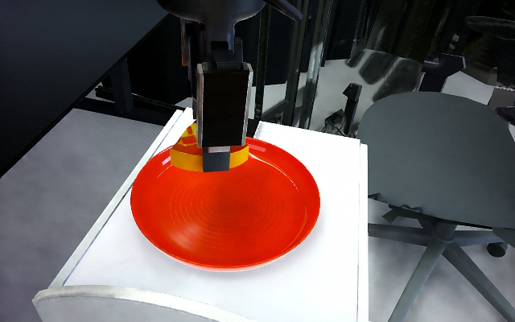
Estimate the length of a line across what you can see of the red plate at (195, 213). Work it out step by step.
Real span ≈ 18.3 cm
Edges: (132, 215), (320, 196)
Apparent span = √((320 − 132)² + (215 − 196)²) = 189 px
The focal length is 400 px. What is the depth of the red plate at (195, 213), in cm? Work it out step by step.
Distance = focal length × real span / apparent span = 400 × 18.3 / 189 = 38.7 cm
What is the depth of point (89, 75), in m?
0.837
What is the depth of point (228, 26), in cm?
25.2
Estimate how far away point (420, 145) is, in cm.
113.2
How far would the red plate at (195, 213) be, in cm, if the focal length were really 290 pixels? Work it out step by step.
Distance = focal length × real span / apparent span = 290 × 18.3 / 189 = 28.1 cm
